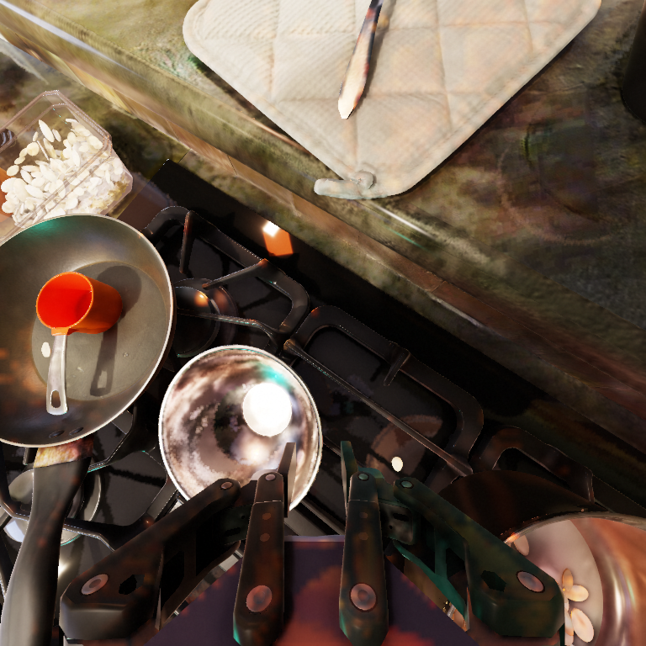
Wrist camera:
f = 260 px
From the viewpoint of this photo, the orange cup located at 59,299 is 24.6 cm away.
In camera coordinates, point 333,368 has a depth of 29.6 cm.
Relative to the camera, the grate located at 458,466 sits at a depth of 22.0 cm.
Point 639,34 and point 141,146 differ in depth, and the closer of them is point 639,34.
